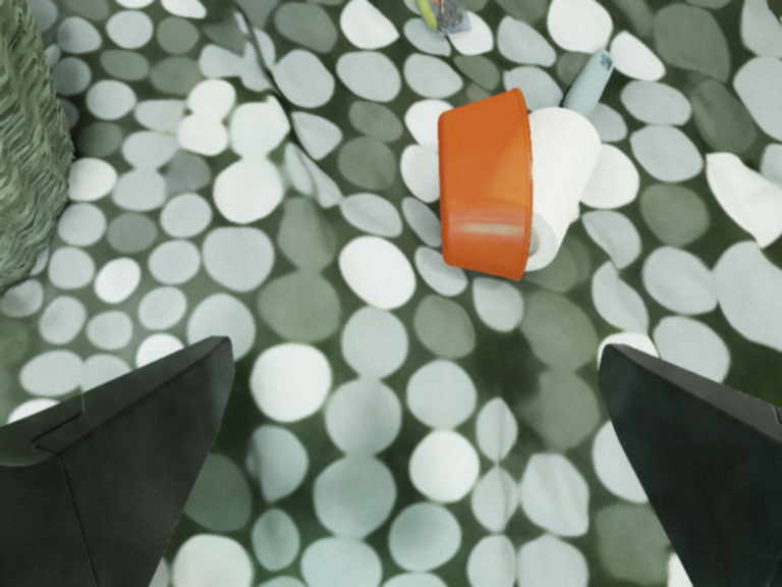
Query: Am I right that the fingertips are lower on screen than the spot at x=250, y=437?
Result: no
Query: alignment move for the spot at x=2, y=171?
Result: 172 mm to the left; 24 mm up
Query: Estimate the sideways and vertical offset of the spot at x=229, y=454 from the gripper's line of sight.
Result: 96 mm to the left; 131 mm down
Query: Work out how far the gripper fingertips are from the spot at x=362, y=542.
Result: 208 mm
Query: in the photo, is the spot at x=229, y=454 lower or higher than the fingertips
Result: lower
